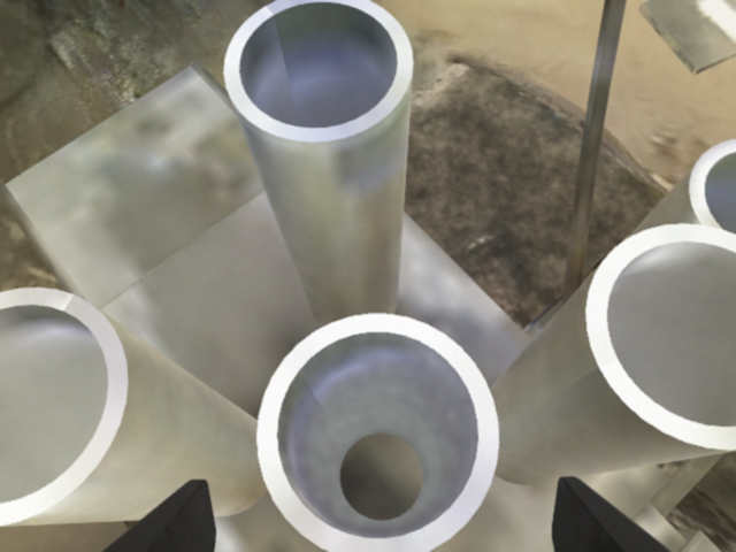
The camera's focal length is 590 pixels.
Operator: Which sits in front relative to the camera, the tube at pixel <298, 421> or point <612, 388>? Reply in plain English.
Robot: Point <612, 388> sits closer.
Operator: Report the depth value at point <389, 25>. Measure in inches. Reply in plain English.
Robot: Roughly 5.7in.
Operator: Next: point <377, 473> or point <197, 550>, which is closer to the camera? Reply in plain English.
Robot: Point <197, 550> is closer.
